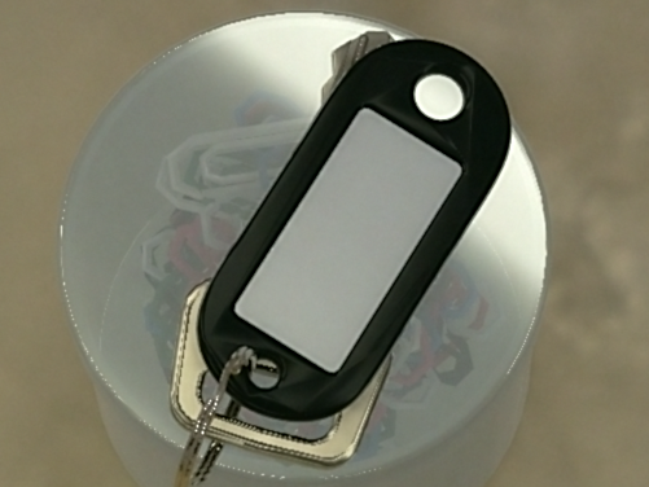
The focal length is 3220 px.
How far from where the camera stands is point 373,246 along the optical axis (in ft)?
1.20

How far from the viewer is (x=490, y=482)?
41.5cm

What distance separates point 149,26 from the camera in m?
0.43

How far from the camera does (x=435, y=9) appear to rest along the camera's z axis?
43.3cm

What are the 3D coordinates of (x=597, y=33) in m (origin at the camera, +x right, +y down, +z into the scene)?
(0.037, -0.028, 0.432)

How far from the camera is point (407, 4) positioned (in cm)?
43.4

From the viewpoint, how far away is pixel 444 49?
0.37 meters

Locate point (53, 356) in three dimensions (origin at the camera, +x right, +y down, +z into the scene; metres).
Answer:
(-0.035, 0.015, 0.420)

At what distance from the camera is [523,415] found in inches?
16.42

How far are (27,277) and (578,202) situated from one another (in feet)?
0.24

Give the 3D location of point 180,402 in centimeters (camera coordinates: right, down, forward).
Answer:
(-1.6, 1.8, 35.9)

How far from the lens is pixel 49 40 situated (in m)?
0.43

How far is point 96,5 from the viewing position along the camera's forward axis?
17.09 inches
